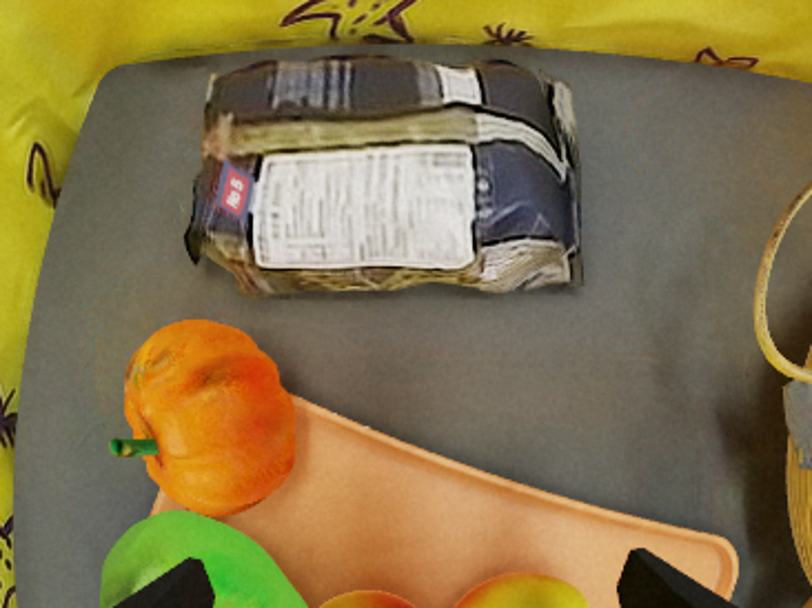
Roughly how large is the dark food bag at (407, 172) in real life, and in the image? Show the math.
Physical span ≈ 20.6 cm
Endpoints: (195, 179), (580, 168)
Span in pixels = √((580 − 195)² + (179 − 168)²) = 385 px
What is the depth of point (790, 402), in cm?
17.6
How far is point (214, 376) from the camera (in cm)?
16.6
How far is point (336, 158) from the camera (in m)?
0.23
